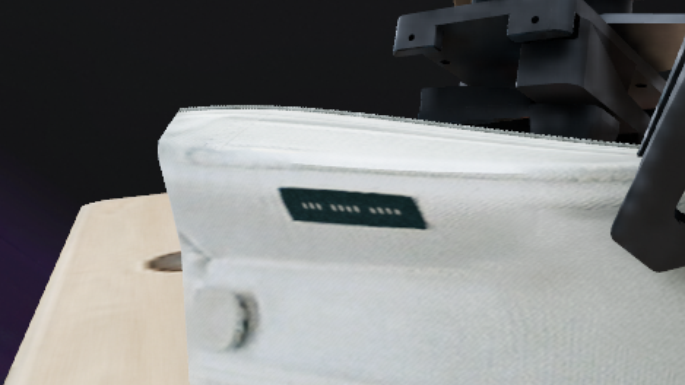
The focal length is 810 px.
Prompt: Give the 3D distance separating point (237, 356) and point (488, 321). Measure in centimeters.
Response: 9.1cm

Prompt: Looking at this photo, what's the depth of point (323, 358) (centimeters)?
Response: 26.1cm

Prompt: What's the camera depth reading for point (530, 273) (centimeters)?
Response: 22.4cm

